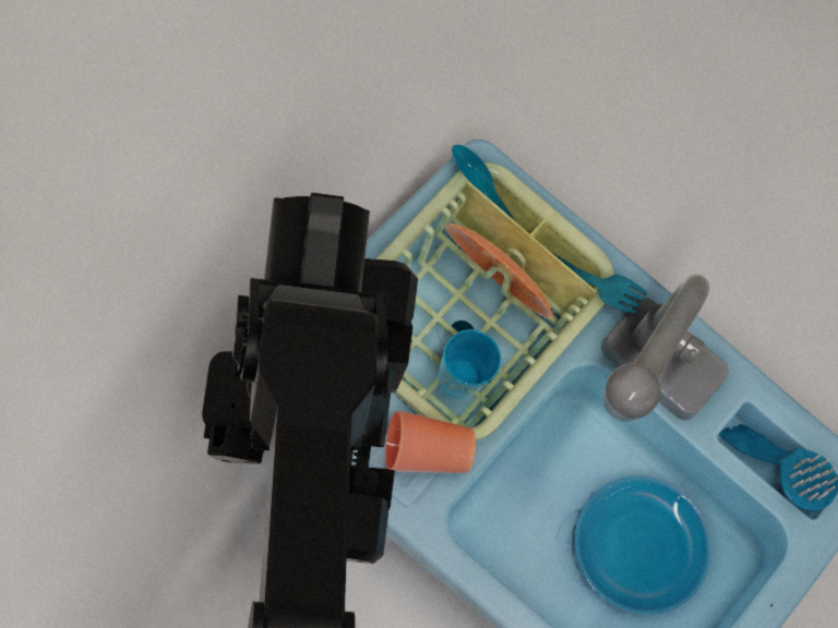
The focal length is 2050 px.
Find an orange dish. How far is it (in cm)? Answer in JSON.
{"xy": [490, 254], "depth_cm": 144.5}
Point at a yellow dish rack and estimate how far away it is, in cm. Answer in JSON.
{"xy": [489, 219], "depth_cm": 147.1}
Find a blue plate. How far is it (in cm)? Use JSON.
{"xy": [661, 531], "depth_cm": 146.4}
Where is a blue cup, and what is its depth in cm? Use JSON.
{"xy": [480, 353], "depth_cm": 145.4}
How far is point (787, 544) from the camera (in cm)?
141.9
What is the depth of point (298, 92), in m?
1.575
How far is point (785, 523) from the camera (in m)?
1.423
